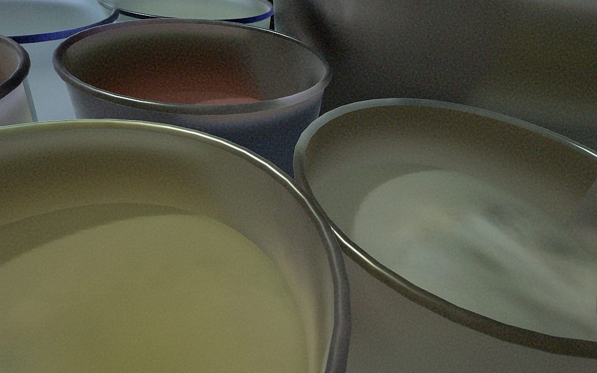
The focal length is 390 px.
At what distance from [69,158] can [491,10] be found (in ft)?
0.508

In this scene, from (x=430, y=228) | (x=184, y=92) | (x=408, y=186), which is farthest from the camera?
(x=184, y=92)

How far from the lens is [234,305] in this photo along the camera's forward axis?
105mm

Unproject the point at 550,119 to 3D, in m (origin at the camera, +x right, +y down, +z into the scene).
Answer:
(0.107, -0.028, 0.165)

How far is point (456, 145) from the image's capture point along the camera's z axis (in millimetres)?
175

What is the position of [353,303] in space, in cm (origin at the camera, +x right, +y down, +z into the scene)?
(1.4, 3.0, 9.9)

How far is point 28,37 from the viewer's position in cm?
17.4

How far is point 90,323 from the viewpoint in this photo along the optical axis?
9.6cm

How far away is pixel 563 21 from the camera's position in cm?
13.9

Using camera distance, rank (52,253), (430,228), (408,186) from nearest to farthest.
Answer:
(52,253), (430,228), (408,186)

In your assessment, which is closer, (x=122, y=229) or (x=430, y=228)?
(x=122, y=229)

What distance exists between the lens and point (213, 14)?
327 mm

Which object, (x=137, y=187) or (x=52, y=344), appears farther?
(x=137, y=187)

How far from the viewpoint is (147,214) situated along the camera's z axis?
13.0 cm

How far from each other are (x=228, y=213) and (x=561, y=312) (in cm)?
10.8

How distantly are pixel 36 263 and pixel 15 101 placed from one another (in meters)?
0.059

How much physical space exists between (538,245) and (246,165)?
112 mm

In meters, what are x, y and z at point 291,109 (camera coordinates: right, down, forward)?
(-0.003, -0.030, 0.151)

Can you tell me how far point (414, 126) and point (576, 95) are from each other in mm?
64

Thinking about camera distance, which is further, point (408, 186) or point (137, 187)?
point (408, 186)

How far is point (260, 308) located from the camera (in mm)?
105

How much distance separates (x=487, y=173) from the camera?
6.89 inches

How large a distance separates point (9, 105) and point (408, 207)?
14.6 centimetres
